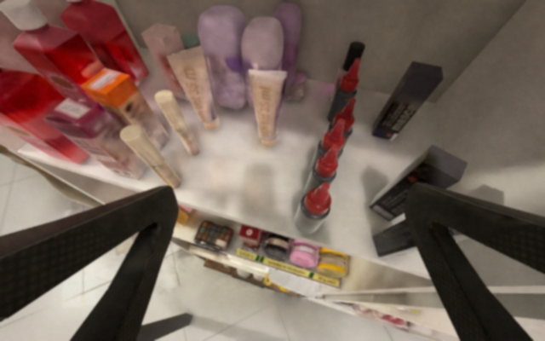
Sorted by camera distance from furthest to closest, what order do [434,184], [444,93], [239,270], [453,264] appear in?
[239,270] → [444,93] → [434,184] → [453,264]

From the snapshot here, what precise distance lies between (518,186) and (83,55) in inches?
20.74

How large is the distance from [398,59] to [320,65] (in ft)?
0.406

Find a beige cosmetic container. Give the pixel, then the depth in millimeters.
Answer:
(262,94), 226 millimeters

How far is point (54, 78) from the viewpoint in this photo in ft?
0.881

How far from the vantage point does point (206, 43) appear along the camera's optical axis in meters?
0.255

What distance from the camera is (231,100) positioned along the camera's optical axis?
320 millimetres

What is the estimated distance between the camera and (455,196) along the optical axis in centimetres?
6.1

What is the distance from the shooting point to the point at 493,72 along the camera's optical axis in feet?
0.834

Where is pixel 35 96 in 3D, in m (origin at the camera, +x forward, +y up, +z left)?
(0.219, 0.081, 0.259)

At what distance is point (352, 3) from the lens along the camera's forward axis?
28.0 centimetres

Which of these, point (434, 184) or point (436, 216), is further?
point (434, 184)

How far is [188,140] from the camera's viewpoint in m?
0.265

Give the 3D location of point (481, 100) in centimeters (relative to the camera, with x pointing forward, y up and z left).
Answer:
(26.2, 9.2, -27.4)

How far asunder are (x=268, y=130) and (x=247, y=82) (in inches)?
3.22

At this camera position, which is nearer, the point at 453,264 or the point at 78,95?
the point at 453,264

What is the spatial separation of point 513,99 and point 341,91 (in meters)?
0.181

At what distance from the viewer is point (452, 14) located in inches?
10.27

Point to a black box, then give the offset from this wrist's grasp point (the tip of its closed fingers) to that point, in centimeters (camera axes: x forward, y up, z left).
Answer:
(445, 164), offset (8.2, 1.5, -13.4)
